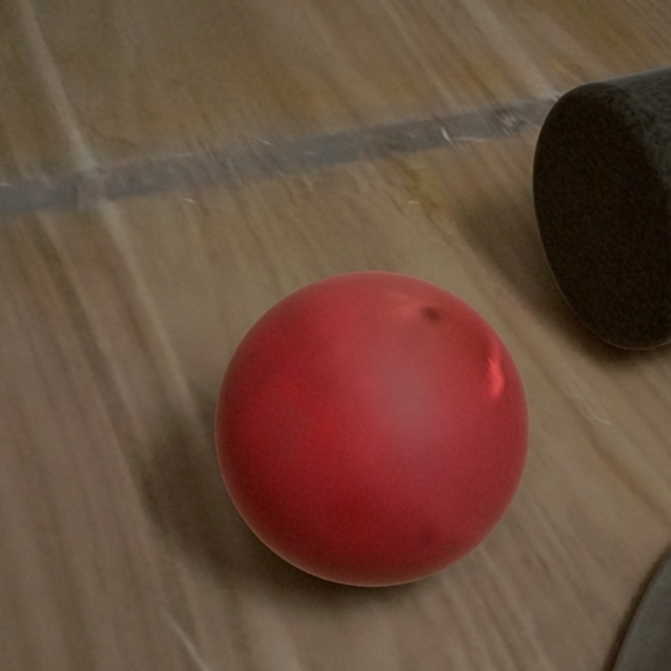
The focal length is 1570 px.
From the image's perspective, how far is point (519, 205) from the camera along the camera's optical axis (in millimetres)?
526

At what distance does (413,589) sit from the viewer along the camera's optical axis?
397 millimetres

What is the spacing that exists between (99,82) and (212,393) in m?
0.170

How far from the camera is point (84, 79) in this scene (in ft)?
1.870

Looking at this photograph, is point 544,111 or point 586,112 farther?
point 544,111

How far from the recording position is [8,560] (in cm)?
39.6

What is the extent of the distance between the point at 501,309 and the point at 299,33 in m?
0.174

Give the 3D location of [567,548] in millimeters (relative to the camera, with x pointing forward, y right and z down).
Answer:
(411, 61, 56)

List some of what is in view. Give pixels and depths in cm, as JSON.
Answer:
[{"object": "red ball", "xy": [413, 431], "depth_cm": 34.7}]

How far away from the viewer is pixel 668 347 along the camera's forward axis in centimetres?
47.5

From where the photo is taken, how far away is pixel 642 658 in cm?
37.5

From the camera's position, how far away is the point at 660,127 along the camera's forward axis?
0.423 metres

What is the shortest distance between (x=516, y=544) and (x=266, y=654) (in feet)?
0.246

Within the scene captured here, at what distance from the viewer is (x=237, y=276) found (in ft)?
1.603

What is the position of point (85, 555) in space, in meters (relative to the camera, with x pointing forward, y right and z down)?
(0.399, -0.064, 0.056)

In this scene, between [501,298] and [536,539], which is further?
[501,298]

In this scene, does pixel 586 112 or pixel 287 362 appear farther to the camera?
pixel 586 112

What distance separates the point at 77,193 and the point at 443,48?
0.165 metres
